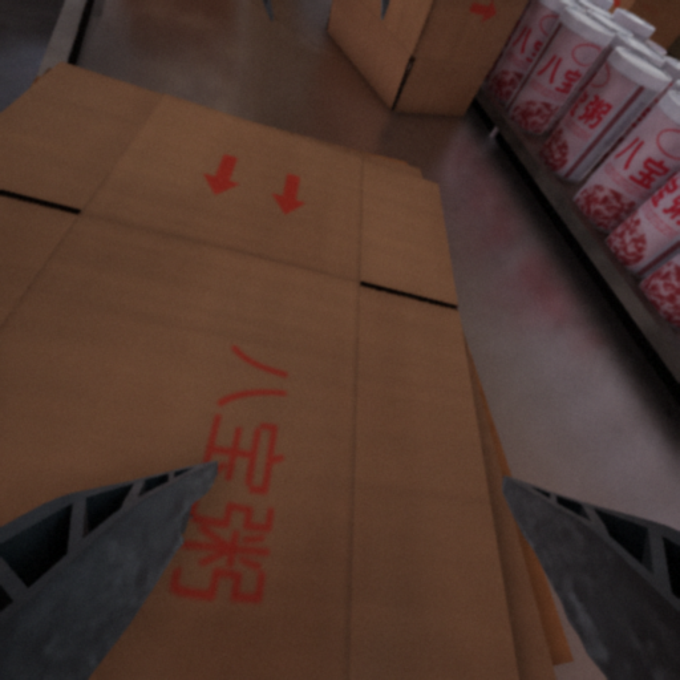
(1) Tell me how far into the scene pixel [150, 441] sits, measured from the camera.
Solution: 14.1 cm
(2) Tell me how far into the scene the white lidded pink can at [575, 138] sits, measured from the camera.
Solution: 44.6 cm
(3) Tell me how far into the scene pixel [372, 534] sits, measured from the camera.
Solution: 14.6 cm
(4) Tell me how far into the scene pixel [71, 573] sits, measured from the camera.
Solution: 6.0 cm
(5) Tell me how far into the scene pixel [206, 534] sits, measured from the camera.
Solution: 13.0 cm
